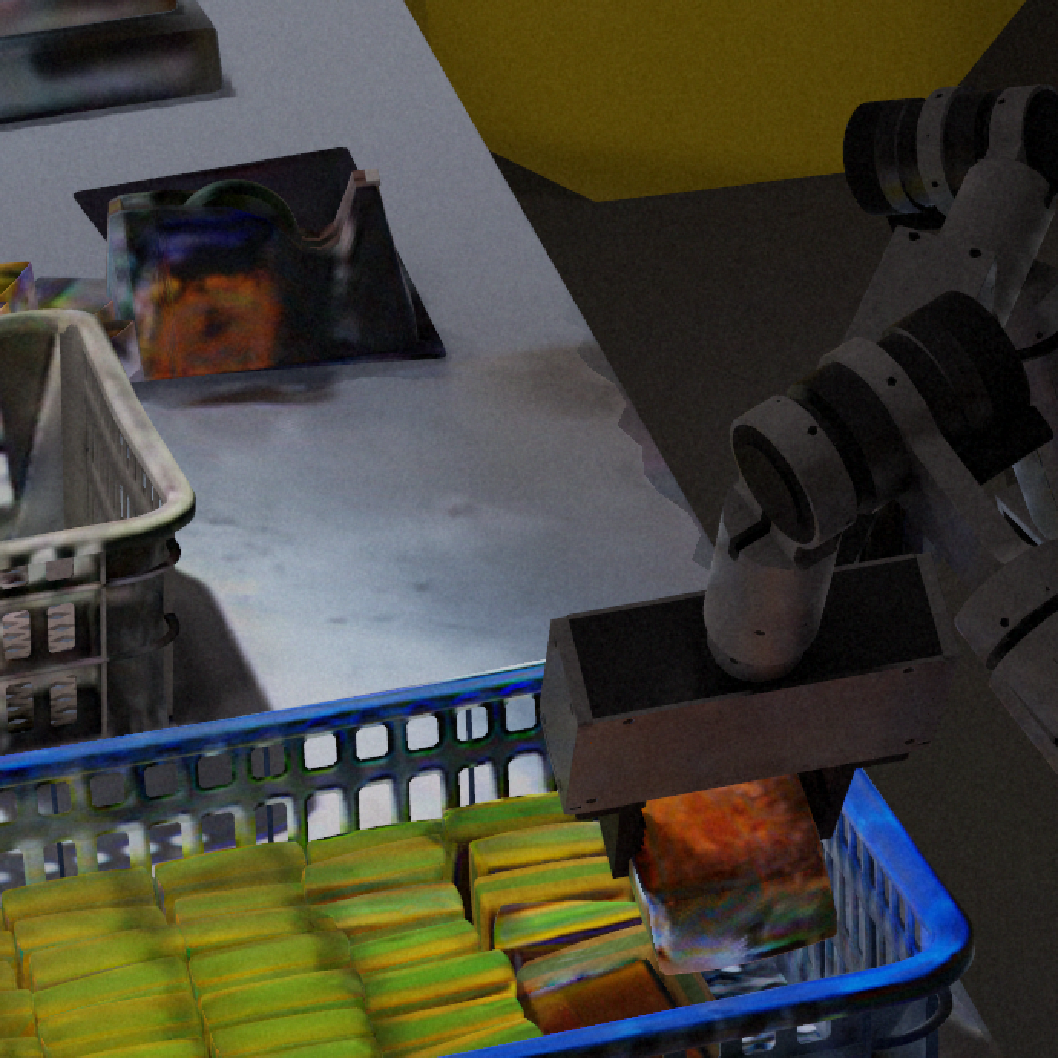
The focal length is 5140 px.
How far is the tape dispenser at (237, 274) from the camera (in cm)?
343.8
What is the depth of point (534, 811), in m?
2.505
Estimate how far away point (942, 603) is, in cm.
186.5
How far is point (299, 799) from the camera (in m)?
2.513
